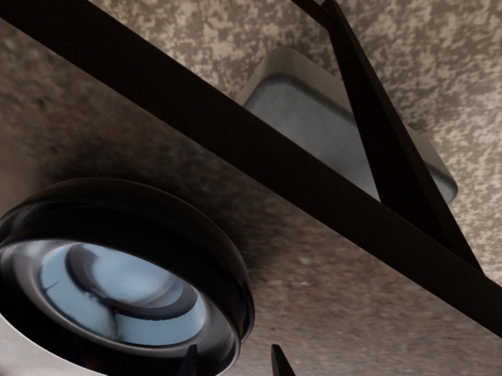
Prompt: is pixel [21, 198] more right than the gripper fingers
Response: no

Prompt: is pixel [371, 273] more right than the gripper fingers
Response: yes

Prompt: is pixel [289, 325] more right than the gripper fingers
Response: yes

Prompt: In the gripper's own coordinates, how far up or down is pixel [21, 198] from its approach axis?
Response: Estimate: 36 mm up.

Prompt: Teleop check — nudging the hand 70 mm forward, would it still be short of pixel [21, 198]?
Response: no

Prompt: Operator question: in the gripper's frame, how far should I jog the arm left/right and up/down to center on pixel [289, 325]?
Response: You'd move 30 mm right and 35 mm down.

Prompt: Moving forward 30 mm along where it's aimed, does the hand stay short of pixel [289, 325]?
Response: yes

